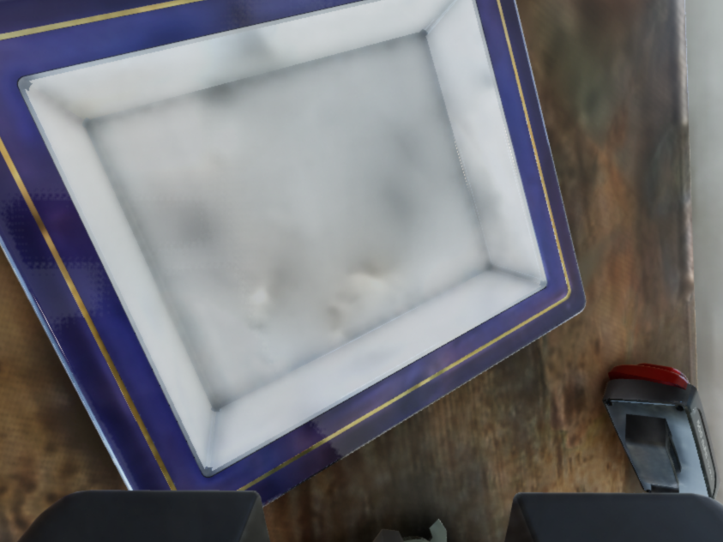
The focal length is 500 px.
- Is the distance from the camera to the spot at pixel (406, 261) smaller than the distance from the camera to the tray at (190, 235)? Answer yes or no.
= No.
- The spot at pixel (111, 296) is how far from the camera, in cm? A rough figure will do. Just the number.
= 12
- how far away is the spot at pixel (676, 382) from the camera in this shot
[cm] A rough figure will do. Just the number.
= 20
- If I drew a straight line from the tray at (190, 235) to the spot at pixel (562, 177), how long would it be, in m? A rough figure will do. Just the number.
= 0.15
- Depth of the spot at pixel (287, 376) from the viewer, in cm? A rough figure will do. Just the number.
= 16
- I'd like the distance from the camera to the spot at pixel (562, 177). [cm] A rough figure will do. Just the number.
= 21
